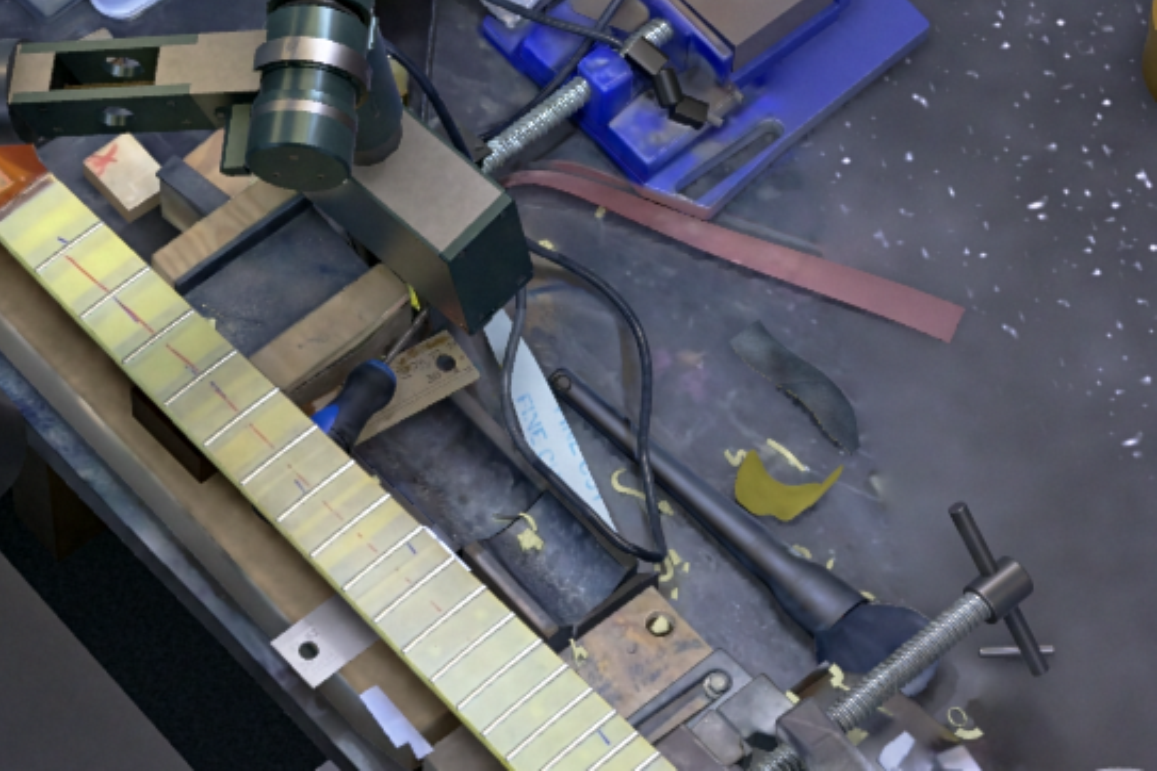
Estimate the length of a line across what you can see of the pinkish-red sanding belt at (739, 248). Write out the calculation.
Actual size ≈ 23.2 cm
Edge pixels: (518, 172), (958, 325)
Size in pixels = √((958 − 518)² + (325 − 172)²) = 466 px
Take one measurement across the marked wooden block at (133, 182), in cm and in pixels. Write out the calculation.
Actual size ≈ 4.0 cm
Edge pixels: (102, 149), (155, 206)
Size in pixels = √((155 − 102)² + (206 − 149)²) = 78 px
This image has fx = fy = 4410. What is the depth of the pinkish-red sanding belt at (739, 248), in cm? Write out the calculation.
Depth = focal length × actual size / size in pixels = 4410 × 23.2 / 466 = 219.6 cm
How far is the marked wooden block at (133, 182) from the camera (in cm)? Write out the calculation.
Depth = focal length × actual size / size in pixels = 4410 × 4.0 / 78 = 226.2 cm
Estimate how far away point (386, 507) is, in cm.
201.1
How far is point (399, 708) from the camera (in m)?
2.019
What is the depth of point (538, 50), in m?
2.228
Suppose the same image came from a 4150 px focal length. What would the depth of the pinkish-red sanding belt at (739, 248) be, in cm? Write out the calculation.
Depth = focal length × actual size / size in pixels = 4150 × 23.2 / 466 = 206.6 cm
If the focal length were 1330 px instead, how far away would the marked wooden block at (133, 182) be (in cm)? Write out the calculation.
Depth = focal length × actual size / size in pixels = 1330 × 4.0 / 78 = 68.2 cm
